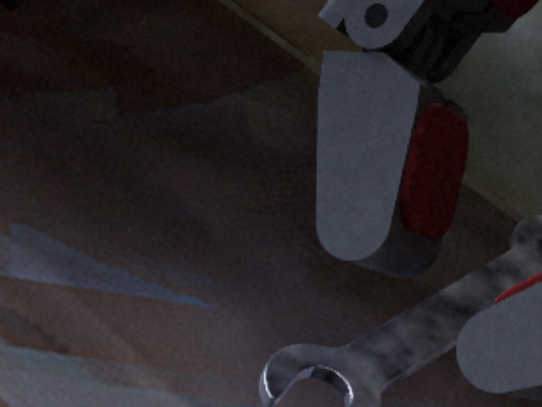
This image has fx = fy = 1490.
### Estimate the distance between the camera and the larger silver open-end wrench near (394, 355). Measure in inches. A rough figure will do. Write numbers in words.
Fourteen inches

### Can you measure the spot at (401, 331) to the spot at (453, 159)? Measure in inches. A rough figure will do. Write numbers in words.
Two inches

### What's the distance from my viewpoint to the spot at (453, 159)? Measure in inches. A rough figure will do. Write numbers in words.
Fifteen inches

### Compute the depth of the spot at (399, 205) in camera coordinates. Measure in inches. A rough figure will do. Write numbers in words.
Fourteen inches

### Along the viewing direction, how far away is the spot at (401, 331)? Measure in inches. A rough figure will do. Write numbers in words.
Fourteen inches

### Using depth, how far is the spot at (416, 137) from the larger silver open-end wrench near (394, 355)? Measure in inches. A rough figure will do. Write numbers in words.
Two inches

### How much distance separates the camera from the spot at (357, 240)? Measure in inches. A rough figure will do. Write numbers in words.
Fourteen inches

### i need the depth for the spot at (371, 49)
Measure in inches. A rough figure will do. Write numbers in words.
Fourteen inches

